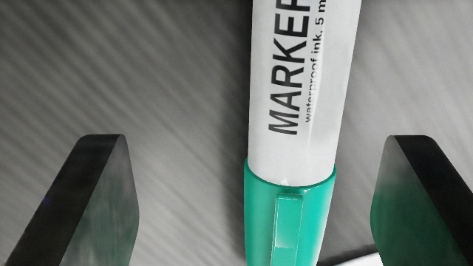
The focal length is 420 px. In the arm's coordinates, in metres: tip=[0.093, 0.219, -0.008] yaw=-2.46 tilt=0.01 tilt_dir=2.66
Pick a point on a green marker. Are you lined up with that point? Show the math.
Green marker: pixel (284, 78)
Where the gripper would land: (246, 93)
Offset right in the picture ~ 0.006 m
Offset up in the picture ~ 0.013 m
Picture right, in the arm's axes = (cos(yaw), sin(yaw)) = (cos(-2.46), sin(-2.46)) = (-0.777, -0.630)
Picture up, in the arm's axes = (-sin(yaw), cos(yaw)) = (0.630, -0.777)
Move = offset right * picture right + offset up * picture up = 0.006 * (-0.777, -0.630) + 0.013 * (0.630, -0.777) = (0.004, -0.014) m
Target = tip + move = (0.093, 0.219) + (0.004, -0.014) = (0.097, 0.205) m
Distance to move = sqrt(0.004**2 + (-0.014)**2) = 0.015 m
Lined up (within 0.02 m)? 0.015 < 0.02, so yes
